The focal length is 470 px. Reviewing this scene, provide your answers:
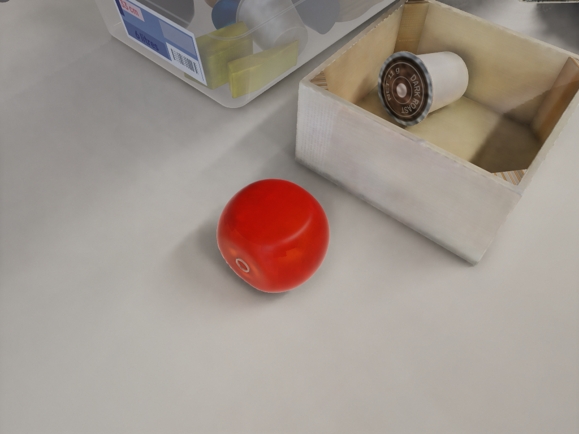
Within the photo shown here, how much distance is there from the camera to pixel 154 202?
11.60 inches

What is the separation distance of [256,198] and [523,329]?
0.156m

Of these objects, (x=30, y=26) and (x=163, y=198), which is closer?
(x=163, y=198)

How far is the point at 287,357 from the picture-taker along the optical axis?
0.237m

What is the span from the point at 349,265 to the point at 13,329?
180 millimetres

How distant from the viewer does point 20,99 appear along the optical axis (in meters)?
0.349

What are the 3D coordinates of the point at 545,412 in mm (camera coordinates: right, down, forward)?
(121, 92, 225)

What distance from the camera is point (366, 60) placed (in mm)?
318

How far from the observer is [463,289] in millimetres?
263

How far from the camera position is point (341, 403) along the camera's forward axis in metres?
0.225

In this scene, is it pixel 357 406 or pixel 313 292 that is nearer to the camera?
pixel 357 406

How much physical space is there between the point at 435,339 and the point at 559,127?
0.424ft

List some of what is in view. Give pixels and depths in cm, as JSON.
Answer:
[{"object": "coffee pod", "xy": [409, 87], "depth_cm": 31.2}]

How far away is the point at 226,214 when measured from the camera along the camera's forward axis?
9.28 inches

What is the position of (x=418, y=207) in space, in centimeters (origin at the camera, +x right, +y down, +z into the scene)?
(7.4, -0.5, 27.1)

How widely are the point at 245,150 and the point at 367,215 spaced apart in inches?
3.73

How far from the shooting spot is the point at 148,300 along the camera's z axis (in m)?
0.254

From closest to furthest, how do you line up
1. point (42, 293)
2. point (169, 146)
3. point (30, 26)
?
point (42, 293)
point (169, 146)
point (30, 26)
